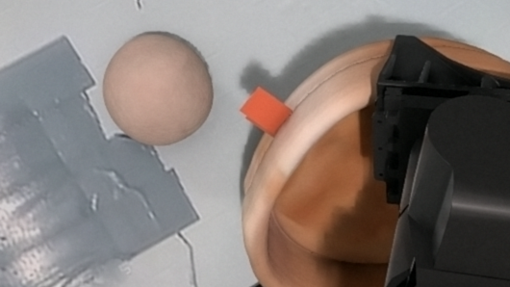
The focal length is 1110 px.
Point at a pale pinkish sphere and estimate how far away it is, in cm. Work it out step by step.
Position in the image: (146, 99)
Edge pixels: (126, 43), (188, 136)
Apparent span = √((188 - 126)² + (136 - 43)²) = 112 px
Real span ≈ 8.7 cm
Distance = focal length · real span / apparent span = 1110 · 8.7 / 112 = 86.2 cm
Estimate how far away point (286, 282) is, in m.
0.759
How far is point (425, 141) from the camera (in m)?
0.491
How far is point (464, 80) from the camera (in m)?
0.645
